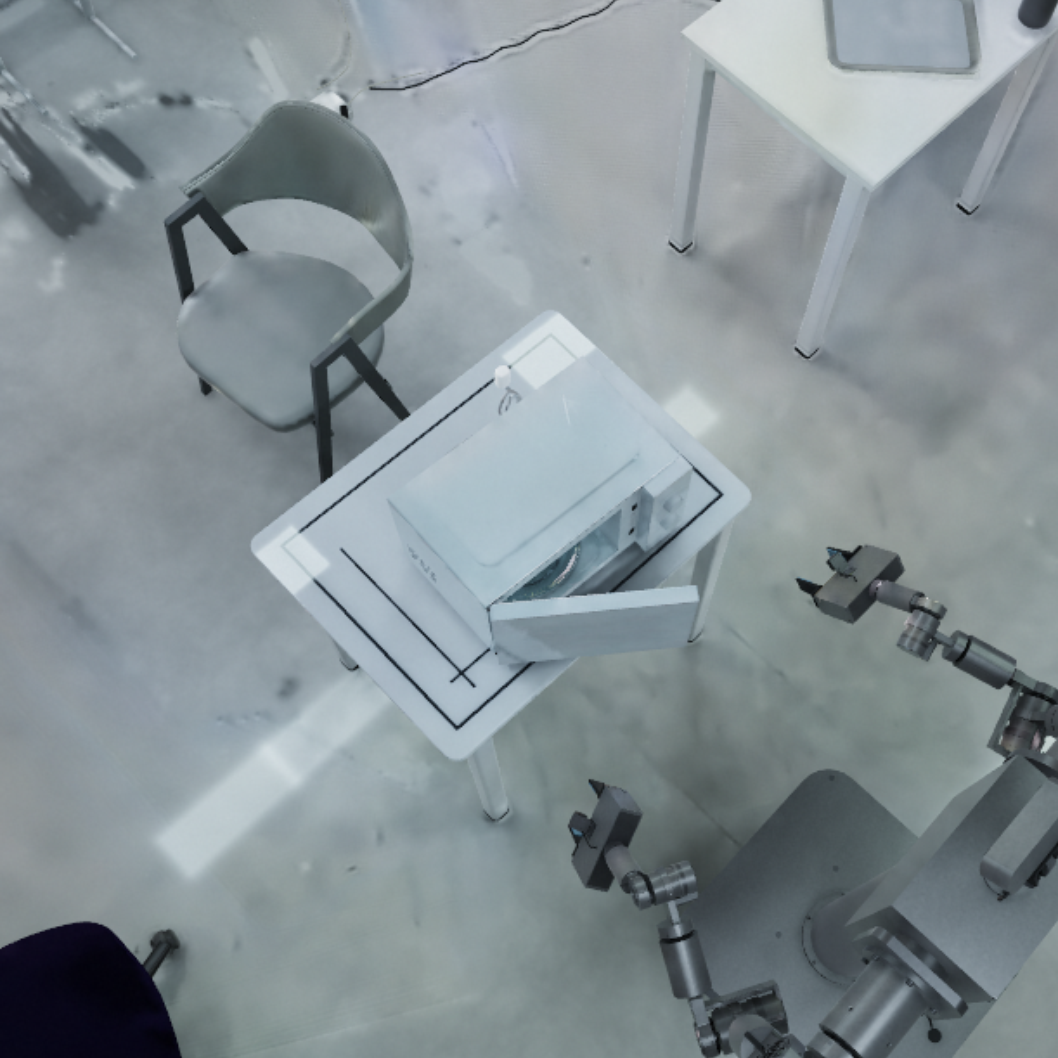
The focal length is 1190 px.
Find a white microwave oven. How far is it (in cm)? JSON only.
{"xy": [589, 432], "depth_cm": 210.3}
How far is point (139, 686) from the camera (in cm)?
294.9
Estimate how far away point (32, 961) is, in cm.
230.0
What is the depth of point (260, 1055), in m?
2.699
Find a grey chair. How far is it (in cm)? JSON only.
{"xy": [265, 333], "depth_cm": 279.6}
